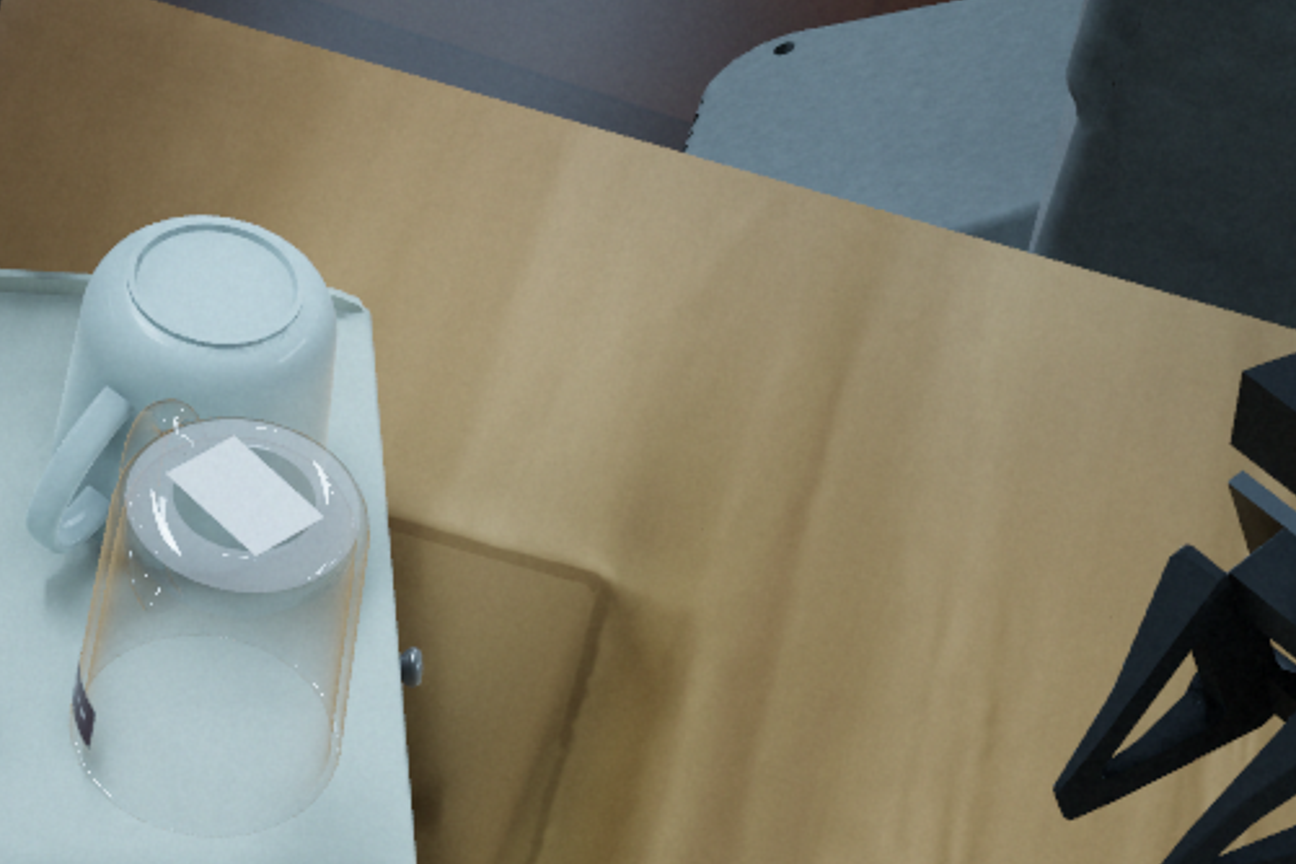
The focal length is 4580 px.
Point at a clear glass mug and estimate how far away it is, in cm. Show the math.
Location: (249, 598)
Endpoints: (184, 832), (267, 422)
Apparent span = sqrt((267 - 184)**2 + (832 - 422)**2) = 418 px
Physical span ~ 11.6 cm
Depth = focal length * physical span / apparent span = 4580 * 11.6 / 418 = 127.1 cm
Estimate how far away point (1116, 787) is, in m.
1.293
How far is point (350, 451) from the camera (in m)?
1.360
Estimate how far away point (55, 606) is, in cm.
129.7
